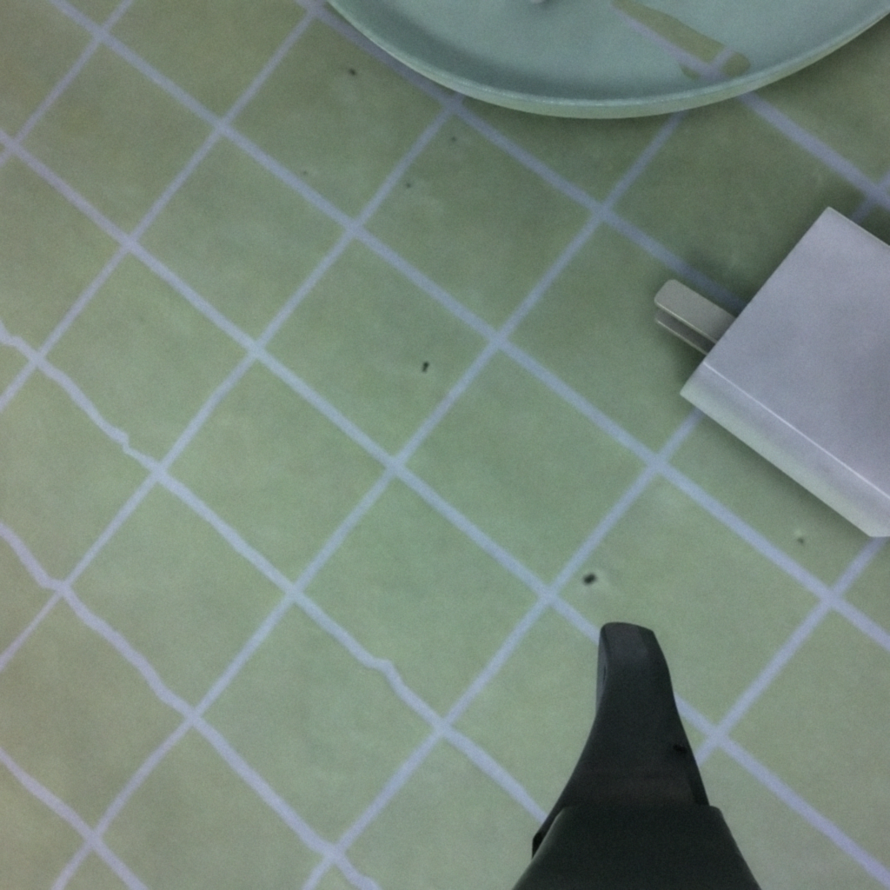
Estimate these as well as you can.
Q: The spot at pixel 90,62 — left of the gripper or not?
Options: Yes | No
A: Yes
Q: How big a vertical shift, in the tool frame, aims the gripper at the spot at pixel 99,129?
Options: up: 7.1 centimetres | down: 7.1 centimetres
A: up: 7.1 centimetres
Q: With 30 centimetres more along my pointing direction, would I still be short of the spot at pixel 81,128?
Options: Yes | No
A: No
